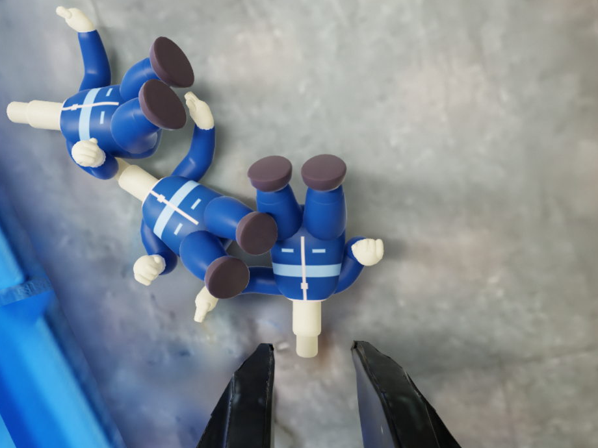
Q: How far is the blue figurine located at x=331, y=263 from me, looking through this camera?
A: Approximately 109 mm
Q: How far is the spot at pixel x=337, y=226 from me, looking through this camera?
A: Approximately 100 mm
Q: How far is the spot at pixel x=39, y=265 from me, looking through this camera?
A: Approximately 132 mm
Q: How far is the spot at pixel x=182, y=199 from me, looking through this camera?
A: Approximately 111 mm
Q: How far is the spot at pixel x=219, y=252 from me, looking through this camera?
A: Approximately 98 mm
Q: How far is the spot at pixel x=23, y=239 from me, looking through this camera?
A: Approximately 130 mm
